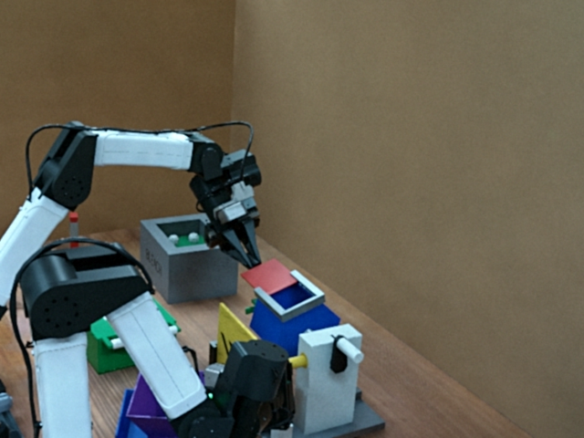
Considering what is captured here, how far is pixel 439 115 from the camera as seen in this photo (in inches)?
58.77

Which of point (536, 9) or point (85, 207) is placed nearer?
point (536, 9)

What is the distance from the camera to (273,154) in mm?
2010

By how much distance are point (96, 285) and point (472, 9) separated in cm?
82.2

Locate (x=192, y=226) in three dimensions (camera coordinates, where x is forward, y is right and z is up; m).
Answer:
(1.896, -0.223, -0.017)

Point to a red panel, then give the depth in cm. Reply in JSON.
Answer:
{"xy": [271, 273], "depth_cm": 145.7}

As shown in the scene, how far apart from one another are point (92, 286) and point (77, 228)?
0.875 metres

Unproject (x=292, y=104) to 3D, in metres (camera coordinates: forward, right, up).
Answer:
(1.905, 0.001, 0.259)

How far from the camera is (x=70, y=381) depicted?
94.4 cm

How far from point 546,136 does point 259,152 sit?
2.966 feet

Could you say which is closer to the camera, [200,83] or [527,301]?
[527,301]

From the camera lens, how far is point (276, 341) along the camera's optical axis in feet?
4.464

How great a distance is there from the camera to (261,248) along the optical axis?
2056 mm

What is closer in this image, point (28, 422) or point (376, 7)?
point (28, 422)

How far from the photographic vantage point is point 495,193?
140.3 centimetres

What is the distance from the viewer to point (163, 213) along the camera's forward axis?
215.5 centimetres

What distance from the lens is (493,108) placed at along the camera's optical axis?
138.0cm

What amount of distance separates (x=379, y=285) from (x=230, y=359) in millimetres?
706
